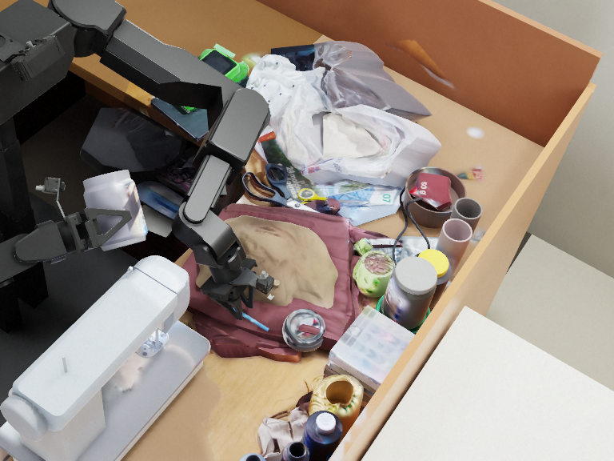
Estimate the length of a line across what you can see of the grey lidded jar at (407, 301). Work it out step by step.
Actual span ≈ 8.8 cm
Endpoints: (384, 293), (428, 308)
Span in the image = √((428 − 384)² + (308 − 293)²) = 46 px
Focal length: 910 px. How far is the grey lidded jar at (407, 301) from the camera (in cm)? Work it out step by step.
Depth = focal length × actual span / span in the image = 910 × 8.8 / 46 = 174.1 cm
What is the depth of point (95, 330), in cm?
142.4
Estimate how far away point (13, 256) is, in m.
1.496
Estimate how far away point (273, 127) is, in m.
2.054
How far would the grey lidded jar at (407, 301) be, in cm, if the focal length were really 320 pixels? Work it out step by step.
Depth = focal length × actual span / span in the image = 320 × 8.8 / 46 = 61.2 cm
